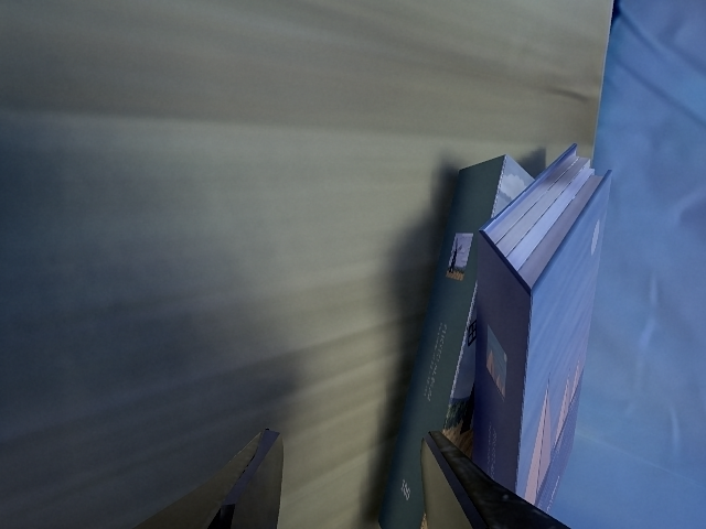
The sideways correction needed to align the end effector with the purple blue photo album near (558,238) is seven centimetres to the right.
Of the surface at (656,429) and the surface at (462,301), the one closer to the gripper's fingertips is the surface at (462,301).
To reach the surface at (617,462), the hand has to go right.
